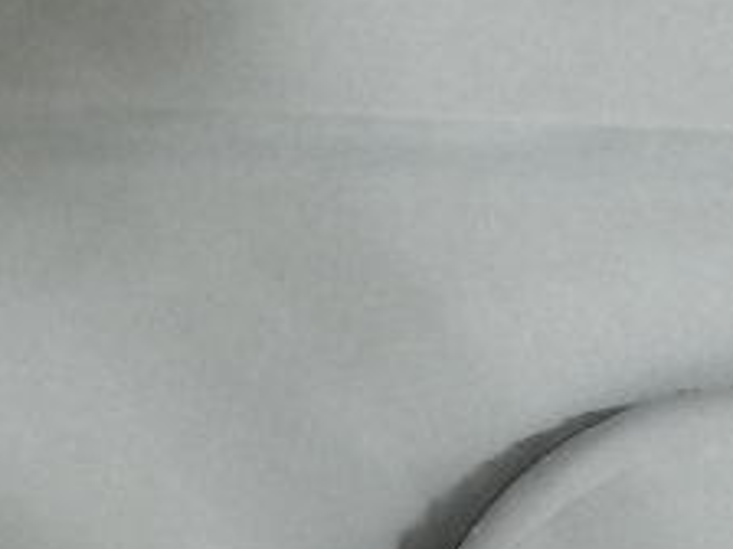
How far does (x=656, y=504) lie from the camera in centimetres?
15.3

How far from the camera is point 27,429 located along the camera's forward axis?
164 millimetres

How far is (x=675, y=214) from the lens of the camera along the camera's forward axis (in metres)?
0.159

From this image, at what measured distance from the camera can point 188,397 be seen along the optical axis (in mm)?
163

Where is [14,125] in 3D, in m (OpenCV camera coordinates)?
(-0.023, -0.010, 0.158)

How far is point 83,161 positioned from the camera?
15.9cm

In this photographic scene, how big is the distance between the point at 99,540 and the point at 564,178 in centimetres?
4.1

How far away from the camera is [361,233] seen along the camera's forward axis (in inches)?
6.29

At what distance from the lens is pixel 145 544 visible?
6.53 inches

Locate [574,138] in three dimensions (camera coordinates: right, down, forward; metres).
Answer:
(0.014, -0.009, 0.157)

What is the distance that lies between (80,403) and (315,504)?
0.018 meters

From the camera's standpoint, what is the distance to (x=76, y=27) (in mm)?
155

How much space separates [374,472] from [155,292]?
0.020 metres

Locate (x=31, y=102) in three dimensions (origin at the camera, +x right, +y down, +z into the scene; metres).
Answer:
(-0.022, -0.011, 0.156)

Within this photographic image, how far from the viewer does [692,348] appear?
16.1 centimetres
